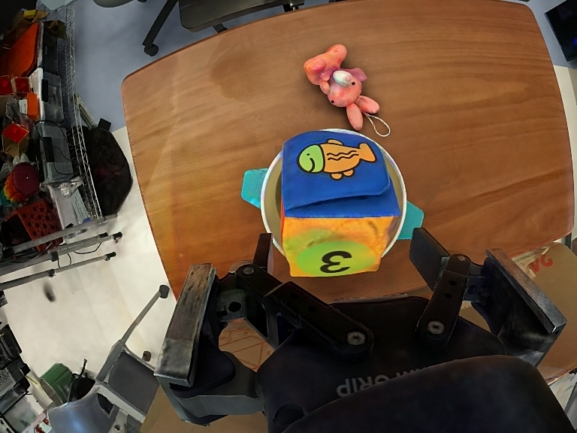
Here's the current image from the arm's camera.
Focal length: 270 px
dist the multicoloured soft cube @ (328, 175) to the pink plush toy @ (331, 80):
12.3 centimetres.
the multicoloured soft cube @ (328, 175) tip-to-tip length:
11.0 centimetres.
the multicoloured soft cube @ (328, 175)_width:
7.5 centimetres.
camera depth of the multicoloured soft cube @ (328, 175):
16.7 centimetres.
